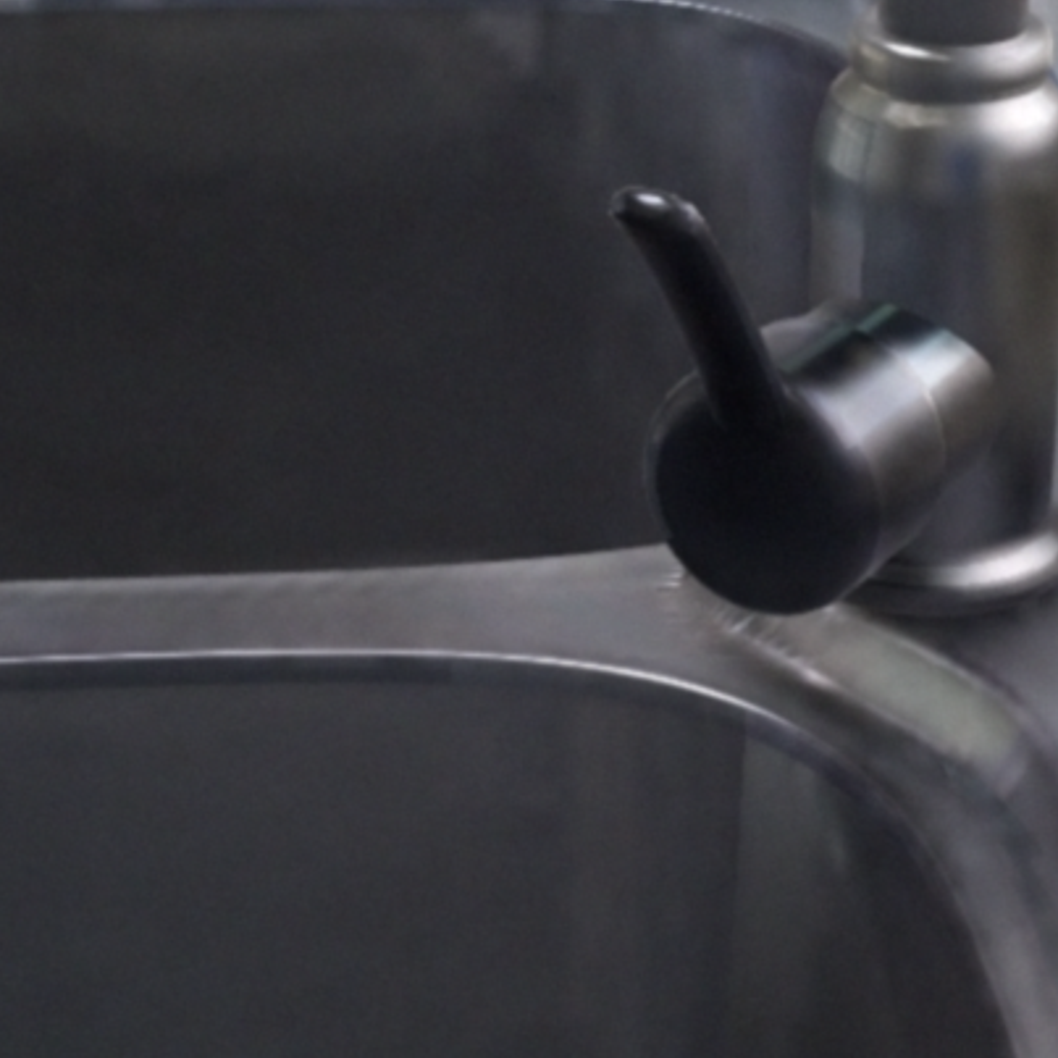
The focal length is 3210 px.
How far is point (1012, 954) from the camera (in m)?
0.457
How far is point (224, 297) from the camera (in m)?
0.908
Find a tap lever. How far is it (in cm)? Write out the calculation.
Position in the image: (799, 413)
Edge pixels: (653, 519), (800, 318)
Apparent size = sqrt((800 - 653)**2 + (519 - 318)**2) = 249 px
Actual size ~ 3.9 cm
Distance from the camera = focal length * actual size / apparent size = 3210 * 3.9 / 249 = 50.3 cm
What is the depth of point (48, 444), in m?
0.919
